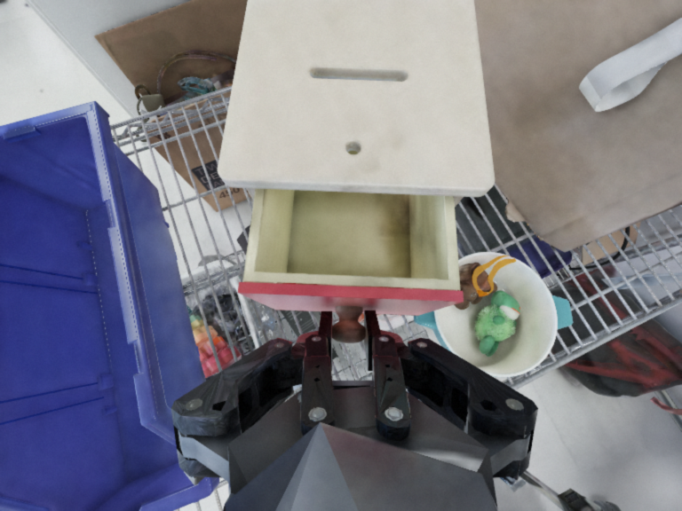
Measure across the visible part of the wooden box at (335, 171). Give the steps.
Physical size: about 14.9 cm
Opposite edges: (217, 171), (493, 171)
Size in pixels = 493 - 217 = 276 px
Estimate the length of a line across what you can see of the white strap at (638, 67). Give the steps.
Physical size: about 3.6 cm
Opposite edges: (628, 48), (648, 84)
Size in pixels = sqrt((648 - 628)^2 + (84 - 48)^2) = 41 px
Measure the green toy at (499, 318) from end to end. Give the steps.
Physical size: about 6.7 cm
Opposite edges: (479, 344), (515, 299)
Size in pixels = sqrt((515 - 479)^2 + (344 - 299)^2) = 58 px
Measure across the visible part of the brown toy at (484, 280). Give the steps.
Physical size: about 4.1 cm
Opposite edges: (475, 262), (490, 293)
Size in pixels = sqrt((490 - 475)^2 + (293 - 262)^2) = 34 px
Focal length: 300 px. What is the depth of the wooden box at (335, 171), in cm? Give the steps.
Depth = focal length * physical size / size in pixels = 300 * 14.9 / 276 = 16.2 cm
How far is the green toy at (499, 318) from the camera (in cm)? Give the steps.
Depth = focal length * physical size / size in pixels = 300 * 6.7 / 58 = 34.7 cm
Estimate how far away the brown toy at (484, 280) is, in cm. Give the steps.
Depth = focal length * physical size / size in pixels = 300 * 4.1 / 34 = 36.2 cm
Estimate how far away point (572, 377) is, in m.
0.990
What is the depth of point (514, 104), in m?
0.362
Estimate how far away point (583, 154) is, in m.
0.326
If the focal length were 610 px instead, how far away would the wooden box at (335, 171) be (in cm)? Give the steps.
Depth = focal length * physical size / size in pixels = 610 * 14.9 / 276 = 32.9 cm
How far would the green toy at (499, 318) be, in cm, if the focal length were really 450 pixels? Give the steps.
Depth = focal length * physical size / size in pixels = 450 * 6.7 / 58 = 52.0 cm
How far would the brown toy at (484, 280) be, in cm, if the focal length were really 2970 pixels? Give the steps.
Depth = focal length * physical size / size in pixels = 2970 * 4.1 / 34 = 358.1 cm
